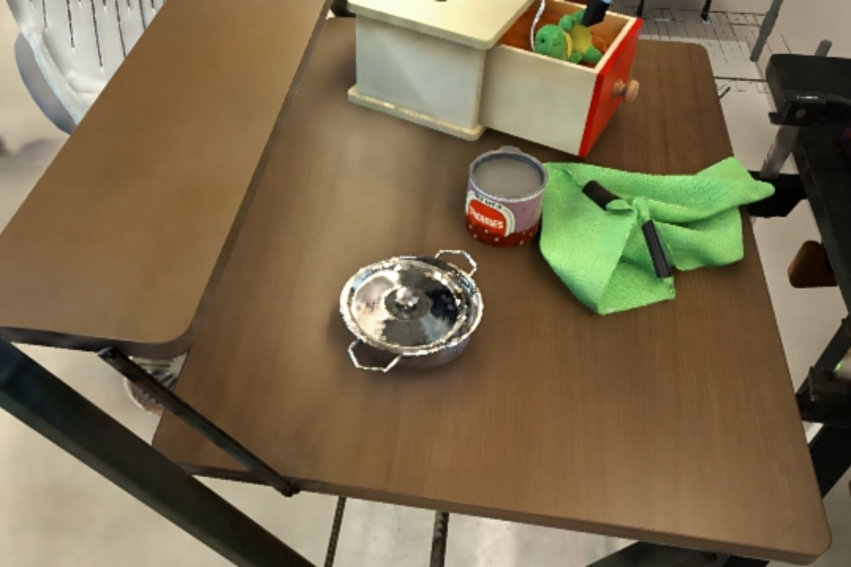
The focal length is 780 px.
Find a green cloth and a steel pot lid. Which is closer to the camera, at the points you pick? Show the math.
Green cloth: at (582, 206), depth ≈ 66.7 cm
Steel pot lid: at (421, 304), depth ≈ 58.4 cm
Depths: 58.4 < 66.7
Closer to the camera: steel pot lid
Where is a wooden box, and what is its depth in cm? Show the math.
Pixel: (434, 75)
Edges: (356, 21), (637, 89)
Apparent size = √((637 − 356)² + (89 − 21)²) = 289 px
True size ≈ 27.4 cm
Distance from the camera = focal length × true size ÷ apparent size = 780 × 27.4 ÷ 289 = 74.0 cm
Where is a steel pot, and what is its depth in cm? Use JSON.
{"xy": [462, 279], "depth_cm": 60.9}
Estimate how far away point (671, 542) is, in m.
0.499
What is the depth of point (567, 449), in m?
0.535
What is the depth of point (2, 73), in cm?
216.9
